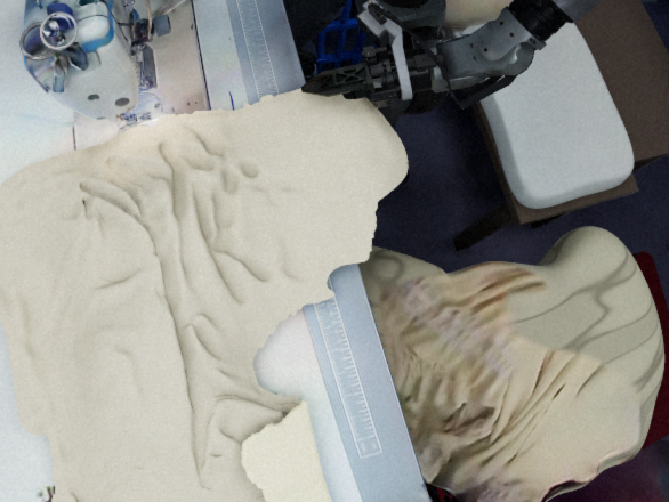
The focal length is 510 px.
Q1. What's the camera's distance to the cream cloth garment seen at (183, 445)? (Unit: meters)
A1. 0.447 m

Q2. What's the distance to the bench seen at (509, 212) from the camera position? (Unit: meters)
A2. 0.979 m

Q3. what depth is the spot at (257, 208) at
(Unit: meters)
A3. 0.532 m

